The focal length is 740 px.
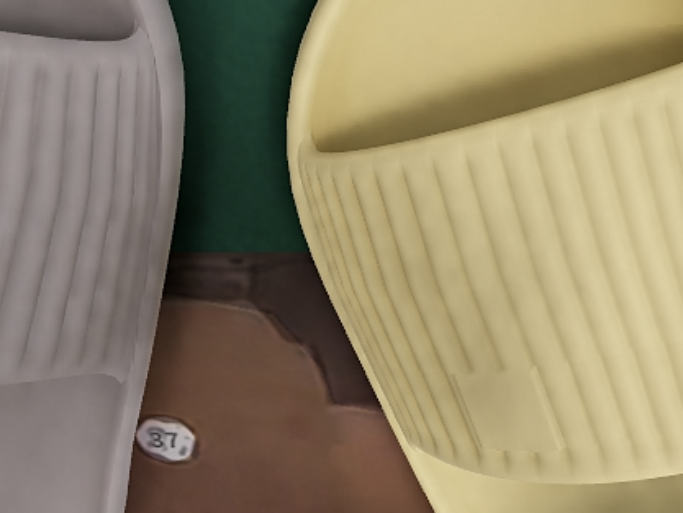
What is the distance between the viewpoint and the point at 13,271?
162 mm

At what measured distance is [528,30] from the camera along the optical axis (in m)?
0.166

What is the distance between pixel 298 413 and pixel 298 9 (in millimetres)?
130

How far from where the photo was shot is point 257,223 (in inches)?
8.35

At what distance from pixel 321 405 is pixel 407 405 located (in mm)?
63

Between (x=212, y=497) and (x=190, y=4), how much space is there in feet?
0.566

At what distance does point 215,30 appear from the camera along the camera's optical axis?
0.187 meters

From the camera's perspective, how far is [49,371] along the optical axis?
0.178 m

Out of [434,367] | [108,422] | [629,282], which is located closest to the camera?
[629,282]

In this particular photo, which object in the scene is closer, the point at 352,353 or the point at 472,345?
the point at 472,345

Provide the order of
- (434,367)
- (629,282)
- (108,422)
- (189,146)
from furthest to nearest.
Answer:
(108,422), (189,146), (434,367), (629,282)

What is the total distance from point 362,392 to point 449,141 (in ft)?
0.374

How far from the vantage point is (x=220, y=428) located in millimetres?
252

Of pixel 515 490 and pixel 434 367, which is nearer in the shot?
pixel 434 367

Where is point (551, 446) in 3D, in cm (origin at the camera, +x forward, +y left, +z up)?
(15.4, -4.3, -3.9)

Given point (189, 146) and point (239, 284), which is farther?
point (239, 284)

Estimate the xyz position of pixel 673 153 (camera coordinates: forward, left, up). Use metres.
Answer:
(0.144, -0.063, 0.020)

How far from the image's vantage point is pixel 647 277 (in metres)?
0.146

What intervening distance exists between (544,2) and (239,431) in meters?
0.165

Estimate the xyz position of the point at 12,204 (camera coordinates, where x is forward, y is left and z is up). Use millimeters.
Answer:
(156, 70, 11)

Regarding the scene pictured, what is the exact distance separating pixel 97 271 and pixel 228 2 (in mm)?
73

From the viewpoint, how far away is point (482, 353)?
158 millimetres

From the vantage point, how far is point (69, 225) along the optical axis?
16.5 cm
